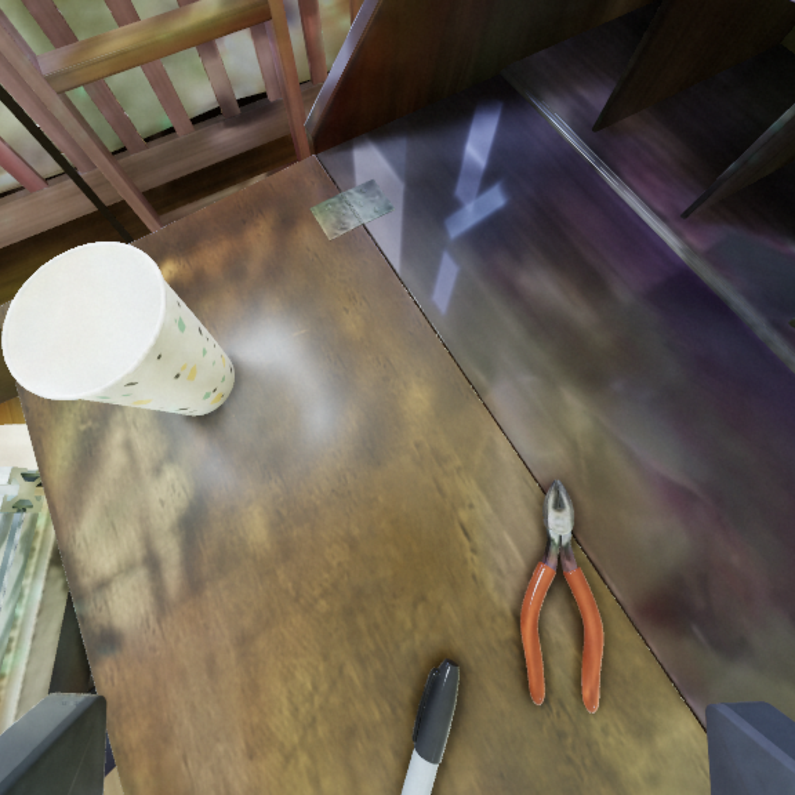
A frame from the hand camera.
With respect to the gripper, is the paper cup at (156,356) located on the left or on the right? Left.
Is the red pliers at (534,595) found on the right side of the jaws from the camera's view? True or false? True.
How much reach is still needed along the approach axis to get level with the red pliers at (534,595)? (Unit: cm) 16.7 cm.
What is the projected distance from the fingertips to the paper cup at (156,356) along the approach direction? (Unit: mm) 118 mm.
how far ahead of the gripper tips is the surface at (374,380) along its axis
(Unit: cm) 21.5 cm.
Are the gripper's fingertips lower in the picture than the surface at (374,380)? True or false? True.
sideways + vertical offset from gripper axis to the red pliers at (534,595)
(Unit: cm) 9.8 cm right, 6.4 cm down.
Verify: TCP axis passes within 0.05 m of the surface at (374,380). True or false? False.
